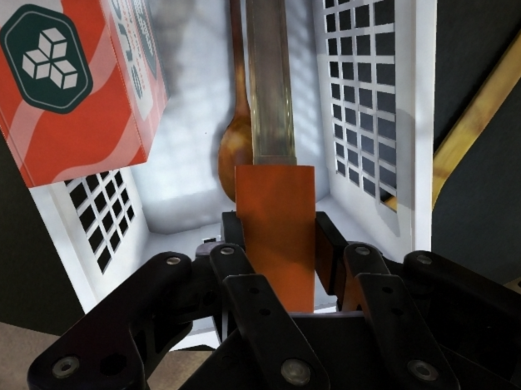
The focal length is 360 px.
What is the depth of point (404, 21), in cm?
15.6
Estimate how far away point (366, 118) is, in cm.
28.0
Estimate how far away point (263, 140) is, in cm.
16.9
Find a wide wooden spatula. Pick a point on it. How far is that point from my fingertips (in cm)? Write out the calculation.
Where the fingertips would meet: pixel (271, 229), depth ~ 17.1 cm
Wide wooden spatula: pixel (497, 93), depth ~ 26.9 cm
Ahead = object depth - fingertip depth = 26.9 - 17.1 = 9.8 cm
Right of the fingertips ~ 18.4 cm
Down from the fingertips ~ -9.4 cm
Distance = sqrt(ahead**2 + right**2 + down**2) = sqrt(9.8**2 + 18.4**2 + (-9.4)**2) = 22.9 cm
